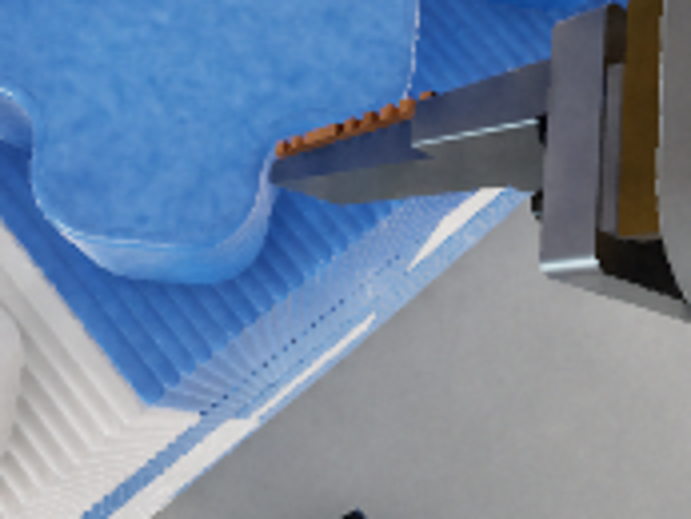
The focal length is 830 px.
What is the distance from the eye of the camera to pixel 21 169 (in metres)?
0.261

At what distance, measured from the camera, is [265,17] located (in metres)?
0.221

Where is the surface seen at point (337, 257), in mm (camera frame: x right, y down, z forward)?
(-3, -1, 268)

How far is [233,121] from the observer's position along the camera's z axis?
0.705ft

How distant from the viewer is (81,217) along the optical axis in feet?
0.681

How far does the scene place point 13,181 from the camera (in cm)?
25.9

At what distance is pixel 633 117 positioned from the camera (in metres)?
0.075

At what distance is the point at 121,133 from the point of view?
0.697 ft

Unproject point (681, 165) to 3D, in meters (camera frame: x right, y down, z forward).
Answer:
(0.026, -0.007, 0.064)

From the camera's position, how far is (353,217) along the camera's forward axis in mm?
265

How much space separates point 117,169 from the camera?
0.211m

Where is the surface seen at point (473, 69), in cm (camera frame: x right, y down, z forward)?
(4.2, -6.4, 27.6)
